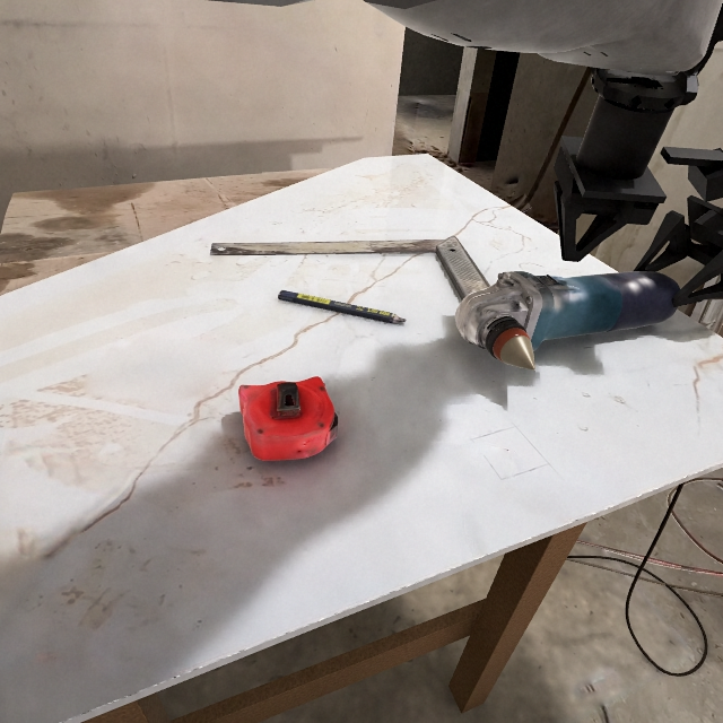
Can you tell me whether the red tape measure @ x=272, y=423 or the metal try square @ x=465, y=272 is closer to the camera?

Measured from the camera, the closer of the red tape measure @ x=272, y=423 and the metal try square @ x=465, y=272 is the red tape measure.

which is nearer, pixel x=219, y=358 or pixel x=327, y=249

Weighing pixel x=219, y=358 against pixel x=327, y=249 for camera distance, the nearer is pixel x=219, y=358.

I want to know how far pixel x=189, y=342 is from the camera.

The distance from the camera to pixel x=189, y=342 is 51.3 cm.

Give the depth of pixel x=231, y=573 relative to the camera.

Looking through the camera, pixel x=231, y=573 is about 32.6 cm away.

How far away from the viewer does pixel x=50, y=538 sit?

The camera is separated from pixel x=50, y=538 by 33.7 cm.

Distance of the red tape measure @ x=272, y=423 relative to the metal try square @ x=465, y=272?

The red tape measure @ x=272, y=423 lies at a distance from the metal try square @ x=465, y=272 of about 36.6 cm.

